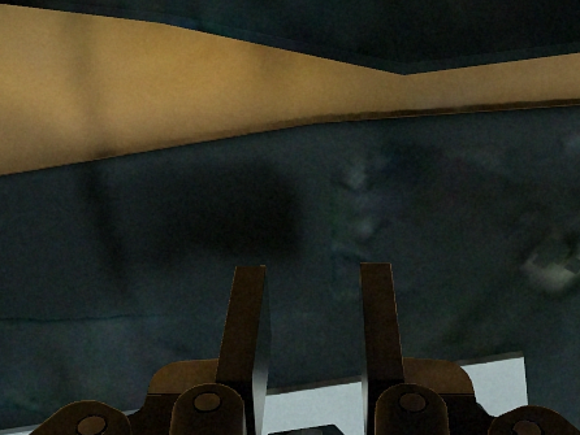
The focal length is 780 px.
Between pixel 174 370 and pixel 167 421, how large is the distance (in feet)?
0.042

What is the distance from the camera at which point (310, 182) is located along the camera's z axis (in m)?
0.227

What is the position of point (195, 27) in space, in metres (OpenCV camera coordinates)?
(-0.022, -0.044, 0.182)

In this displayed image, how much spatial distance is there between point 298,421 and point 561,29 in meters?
0.155

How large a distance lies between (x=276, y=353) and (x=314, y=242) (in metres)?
0.045

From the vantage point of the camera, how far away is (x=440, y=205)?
9.02 inches

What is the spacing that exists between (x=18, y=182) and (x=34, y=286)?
3.6 centimetres

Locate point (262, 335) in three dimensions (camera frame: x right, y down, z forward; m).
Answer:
(-0.006, 0.024, 0.156)

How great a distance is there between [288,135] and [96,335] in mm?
95

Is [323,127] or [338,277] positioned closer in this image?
[323,127]

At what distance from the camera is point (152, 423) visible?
13.3cm

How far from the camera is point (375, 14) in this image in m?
0.188

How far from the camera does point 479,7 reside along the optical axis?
0.187 meters

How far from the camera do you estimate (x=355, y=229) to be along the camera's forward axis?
0.234 metres

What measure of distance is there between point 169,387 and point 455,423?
51 mm

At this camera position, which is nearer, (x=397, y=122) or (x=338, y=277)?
(x=397, y=122)

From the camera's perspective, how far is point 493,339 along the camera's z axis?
25.2 cm

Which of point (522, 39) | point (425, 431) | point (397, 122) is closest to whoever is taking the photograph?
point (425, 431)

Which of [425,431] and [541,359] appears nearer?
[425,431]

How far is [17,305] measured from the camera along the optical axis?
252 mm

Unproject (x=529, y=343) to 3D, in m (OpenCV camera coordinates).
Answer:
(0.079, 0.042, 0.252)

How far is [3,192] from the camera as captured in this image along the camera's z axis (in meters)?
0.233

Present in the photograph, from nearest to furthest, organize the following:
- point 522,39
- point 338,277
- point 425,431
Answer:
1. point 425,431
2. point 522,39
3. point 338,277
